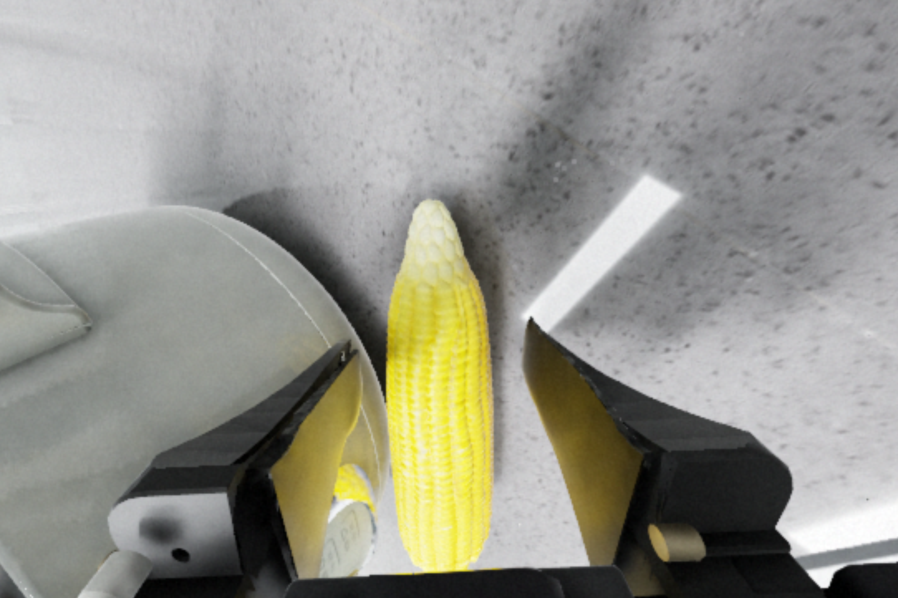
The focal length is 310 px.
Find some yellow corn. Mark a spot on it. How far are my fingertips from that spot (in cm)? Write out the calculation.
Where the fingertips would meet: pixel (440, 354), depth ~ 12.3 cm
Yellow corn: pixel (448, 517), depth ~ 13.1 cm
Forward = object depth - fingertip depth = 13.1 - 12.3 = 0.8 cm
Right of the fingertips ~ 0.4 cm
Down from the fingertips ~ 7.2 cm
Total distance = sqrt(forward**2 + right**2 + down**2) = sqrt(0.8**2 + 0.4**2 + 7.2**2) = 7.3 cm
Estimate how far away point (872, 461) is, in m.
0.099
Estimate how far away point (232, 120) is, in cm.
17.7
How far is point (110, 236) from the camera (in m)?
0.128
